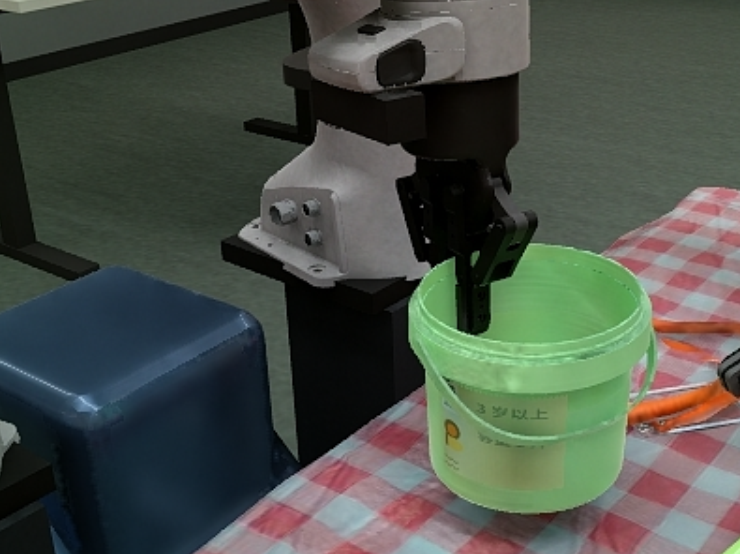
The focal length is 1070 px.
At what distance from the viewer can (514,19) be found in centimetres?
61.1

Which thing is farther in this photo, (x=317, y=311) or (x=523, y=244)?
(x=317, y=311)

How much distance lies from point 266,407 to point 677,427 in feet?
1.17

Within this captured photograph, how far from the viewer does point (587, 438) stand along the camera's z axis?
61.7 cm

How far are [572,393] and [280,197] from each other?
0.50m

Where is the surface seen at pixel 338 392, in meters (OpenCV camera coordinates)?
(-0.031, 0.114, 1.056)

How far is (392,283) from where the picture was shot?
0.97 metres

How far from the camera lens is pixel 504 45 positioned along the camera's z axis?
611mm

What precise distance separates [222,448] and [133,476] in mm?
94

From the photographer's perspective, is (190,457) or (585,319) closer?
(585,319)

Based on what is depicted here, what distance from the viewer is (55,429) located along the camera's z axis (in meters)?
0.80

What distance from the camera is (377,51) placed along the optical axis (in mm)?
585

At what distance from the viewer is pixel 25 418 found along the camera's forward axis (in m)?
0.82

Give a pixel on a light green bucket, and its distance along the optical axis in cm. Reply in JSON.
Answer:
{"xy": [529, 399], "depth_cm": 59.7}

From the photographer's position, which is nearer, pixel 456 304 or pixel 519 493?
pixel 519 493

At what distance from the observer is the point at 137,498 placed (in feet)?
2.75

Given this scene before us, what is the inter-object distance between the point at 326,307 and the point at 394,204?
0.13m

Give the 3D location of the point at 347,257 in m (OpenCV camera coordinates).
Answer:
(-0.020, -0.018, 0.975)
